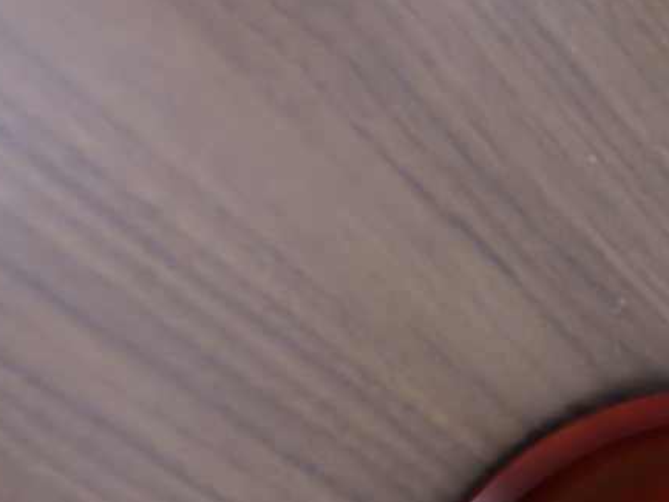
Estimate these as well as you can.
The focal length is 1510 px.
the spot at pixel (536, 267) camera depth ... 318 mm.
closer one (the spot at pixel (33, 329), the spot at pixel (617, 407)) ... The spot at pixel (33, 329).
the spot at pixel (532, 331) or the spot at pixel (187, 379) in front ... The spot at pixel (187, 379).
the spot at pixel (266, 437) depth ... 287 mm.
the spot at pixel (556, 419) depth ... 328 mm.
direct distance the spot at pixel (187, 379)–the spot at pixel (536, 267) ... 83 mm.
